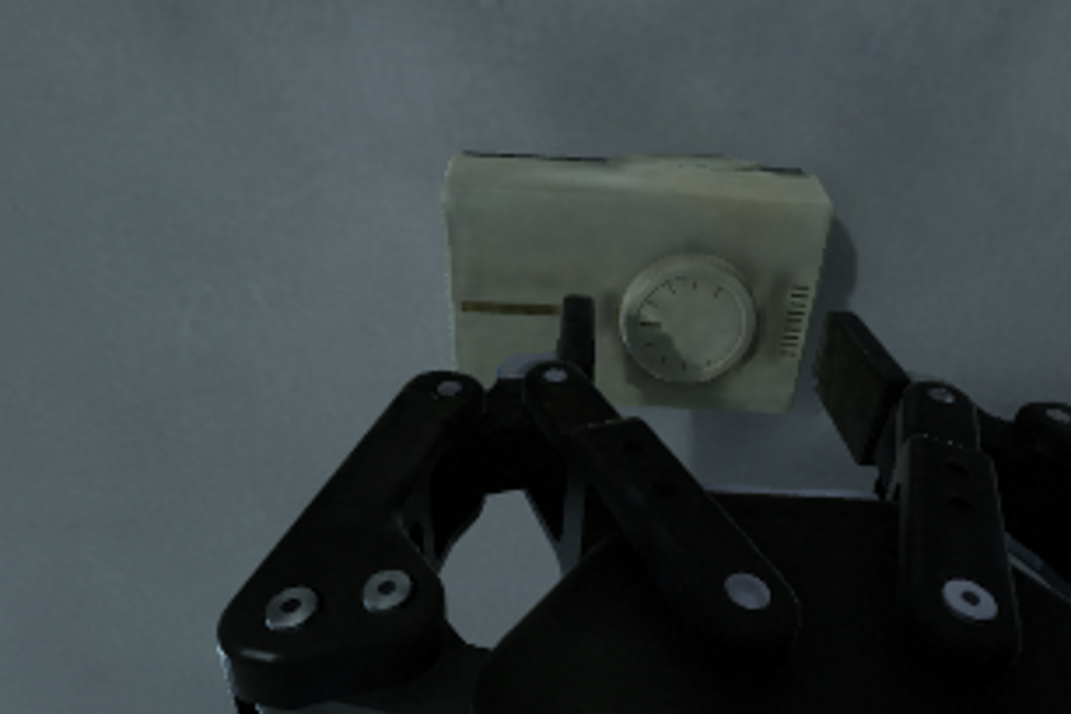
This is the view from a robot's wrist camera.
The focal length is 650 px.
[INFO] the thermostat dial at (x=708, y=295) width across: 3.9 centimetres
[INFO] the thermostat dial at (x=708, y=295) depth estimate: 18.4 centimetres
